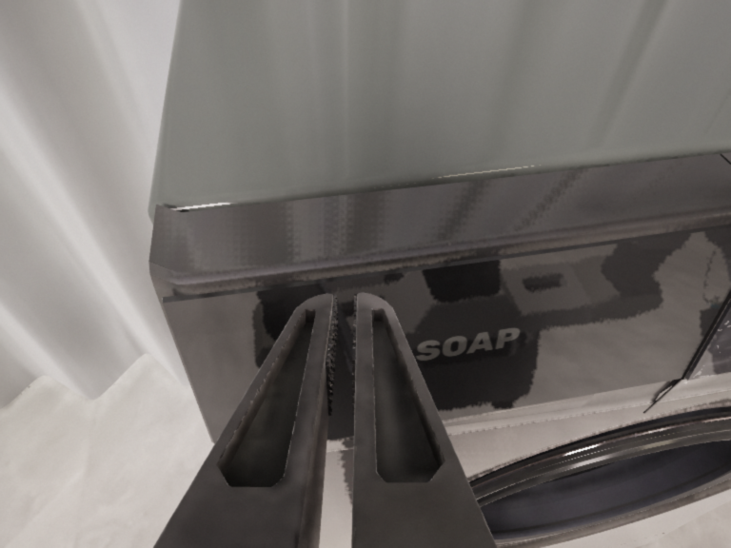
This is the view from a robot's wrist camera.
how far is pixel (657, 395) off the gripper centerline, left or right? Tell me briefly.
Looks like 150 millimetres right.
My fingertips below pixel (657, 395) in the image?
No.
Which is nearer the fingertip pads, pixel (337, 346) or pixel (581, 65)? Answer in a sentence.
That's pixel (337, 346).
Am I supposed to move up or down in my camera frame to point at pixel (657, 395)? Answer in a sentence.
It's down.
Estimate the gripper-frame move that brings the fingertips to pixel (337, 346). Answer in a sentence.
It's 6 millimetres left, 41 millimetres down and 42 millimetres forward in the gripper's frame.
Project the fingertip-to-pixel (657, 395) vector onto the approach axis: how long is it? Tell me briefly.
Approx. 88 millimetres.
